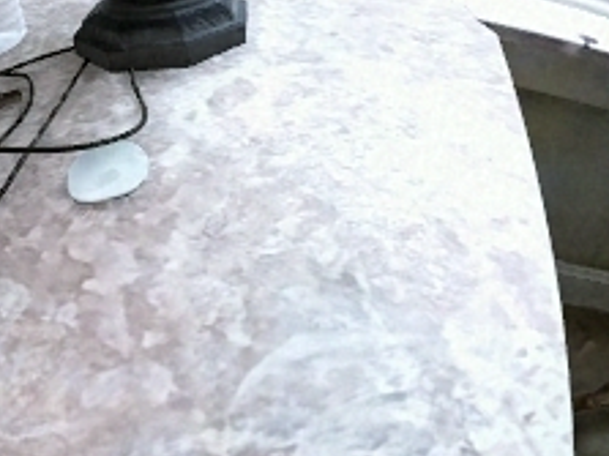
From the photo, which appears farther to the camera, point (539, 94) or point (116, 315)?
point (539, 94)

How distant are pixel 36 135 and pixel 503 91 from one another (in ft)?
0.992

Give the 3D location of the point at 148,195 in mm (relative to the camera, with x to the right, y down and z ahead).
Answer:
(-74, -16, 237)

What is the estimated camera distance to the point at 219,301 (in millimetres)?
196

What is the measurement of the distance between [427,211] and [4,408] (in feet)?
0.655

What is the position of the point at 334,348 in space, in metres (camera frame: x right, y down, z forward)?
(0.011, 0.044, 0.184)

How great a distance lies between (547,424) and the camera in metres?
0.164

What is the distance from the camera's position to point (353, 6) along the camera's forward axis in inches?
16.69

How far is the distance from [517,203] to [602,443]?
699 millimetres

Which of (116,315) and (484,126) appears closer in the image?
(116,315)

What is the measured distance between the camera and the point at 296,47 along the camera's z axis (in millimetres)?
356

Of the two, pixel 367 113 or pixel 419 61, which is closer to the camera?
pixel 367 113

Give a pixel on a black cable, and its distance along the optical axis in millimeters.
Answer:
[4,99], 288 millimeters

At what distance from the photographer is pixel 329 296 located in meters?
0.201

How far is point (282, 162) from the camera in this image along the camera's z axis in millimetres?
259

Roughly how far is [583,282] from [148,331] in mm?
881

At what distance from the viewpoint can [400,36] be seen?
1.254ft

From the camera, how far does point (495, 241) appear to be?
8.99 inches
